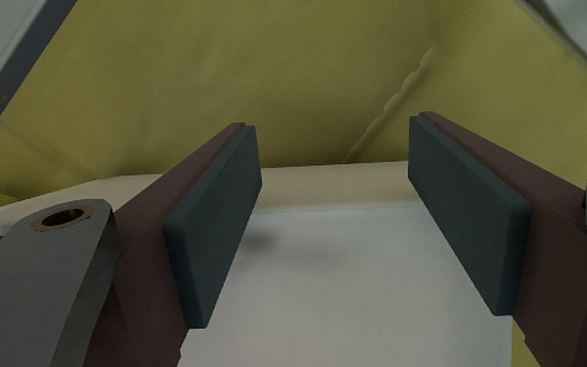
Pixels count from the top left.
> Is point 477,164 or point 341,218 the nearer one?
Point 477,164.
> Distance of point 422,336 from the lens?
3.9 inches.
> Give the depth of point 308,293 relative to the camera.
3.9 inches.
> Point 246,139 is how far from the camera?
3.7 inches.
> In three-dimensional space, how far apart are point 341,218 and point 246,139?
1.3 inches.
